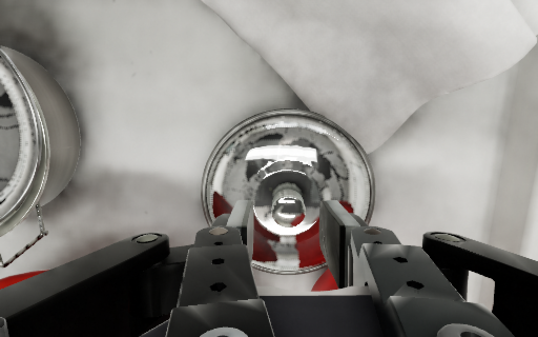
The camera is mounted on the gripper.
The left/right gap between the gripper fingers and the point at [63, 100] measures 0.111 m left.
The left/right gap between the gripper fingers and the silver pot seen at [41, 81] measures 0.115 m left.
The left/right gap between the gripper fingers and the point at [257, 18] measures 0.013 m left.
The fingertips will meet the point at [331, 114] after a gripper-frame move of 0.023 m right, 0.046 m up and 0.028 m forward.
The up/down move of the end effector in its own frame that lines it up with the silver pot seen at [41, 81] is 0.061 m up.
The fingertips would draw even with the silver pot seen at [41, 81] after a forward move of 0.021 m.
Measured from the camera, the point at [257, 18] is 0.149 m away.
